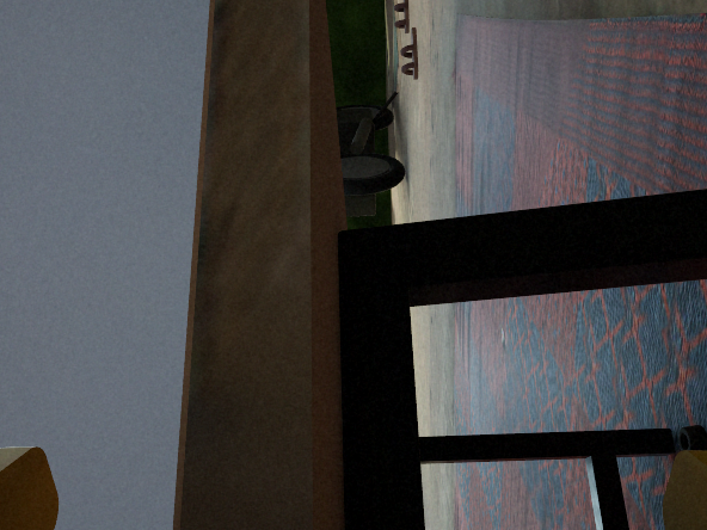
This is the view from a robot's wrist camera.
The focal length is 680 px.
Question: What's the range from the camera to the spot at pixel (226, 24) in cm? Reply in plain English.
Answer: Roughly 12.8 cm.

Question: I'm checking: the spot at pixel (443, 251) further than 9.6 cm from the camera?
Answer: Yep

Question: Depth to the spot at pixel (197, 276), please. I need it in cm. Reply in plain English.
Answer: Depth: 10.8 cm.

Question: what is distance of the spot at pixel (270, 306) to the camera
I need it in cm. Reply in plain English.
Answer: The depth is 10.5 cm.

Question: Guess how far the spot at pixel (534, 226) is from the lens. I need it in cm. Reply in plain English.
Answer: 20.2 cm, roughly.

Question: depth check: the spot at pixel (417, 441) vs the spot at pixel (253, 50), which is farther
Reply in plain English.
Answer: That's the spot at pixel (417, 441).

